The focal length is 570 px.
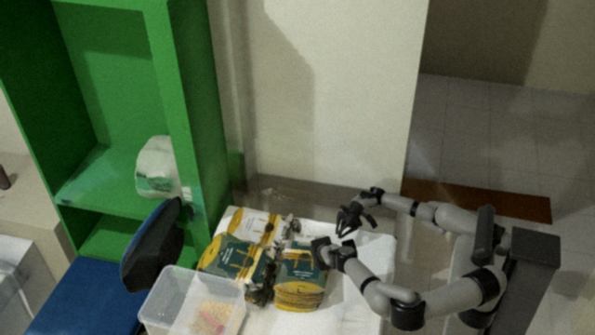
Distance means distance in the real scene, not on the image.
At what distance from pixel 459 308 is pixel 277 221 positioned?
918 mm

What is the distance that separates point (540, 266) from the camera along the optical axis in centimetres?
151.7

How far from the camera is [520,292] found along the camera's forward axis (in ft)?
5.280

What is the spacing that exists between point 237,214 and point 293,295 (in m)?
0.440

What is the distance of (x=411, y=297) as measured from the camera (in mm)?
1382

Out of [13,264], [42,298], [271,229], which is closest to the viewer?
[271,229]

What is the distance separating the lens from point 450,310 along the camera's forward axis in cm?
141.1

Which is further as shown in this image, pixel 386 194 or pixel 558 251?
pixel 386 194

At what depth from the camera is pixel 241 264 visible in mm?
1960

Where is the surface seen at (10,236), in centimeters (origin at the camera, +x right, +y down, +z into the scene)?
(-134.2, 32.4, 265.1)

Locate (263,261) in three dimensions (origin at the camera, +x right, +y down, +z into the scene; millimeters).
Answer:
(-119, 327, 1982)

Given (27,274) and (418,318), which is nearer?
(418,318)

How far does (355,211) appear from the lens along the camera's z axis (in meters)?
2.068

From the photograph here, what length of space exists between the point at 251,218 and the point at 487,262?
0.935 meters

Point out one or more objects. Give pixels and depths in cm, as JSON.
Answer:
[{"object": "clear plastic container", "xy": [192, 301], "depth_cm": 181.7}, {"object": "green yellow packaging box", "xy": [235, 251], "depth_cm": 199.2}, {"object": "white yellow packaging box", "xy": [269, 227], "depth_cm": 217.0}]

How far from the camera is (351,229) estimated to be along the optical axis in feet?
6.861

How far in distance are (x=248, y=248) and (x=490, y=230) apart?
84.4cm

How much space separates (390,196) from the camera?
7.122ft
